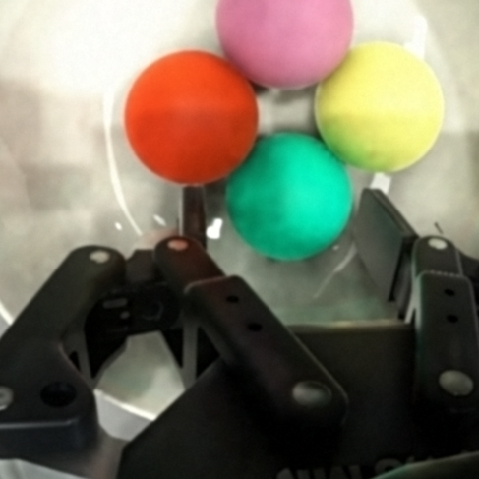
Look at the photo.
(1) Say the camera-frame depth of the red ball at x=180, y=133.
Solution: About 132 millimetres.
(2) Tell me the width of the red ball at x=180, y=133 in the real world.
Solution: About 38 millimetres.
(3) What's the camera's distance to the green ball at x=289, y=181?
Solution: About 141 millimetres.
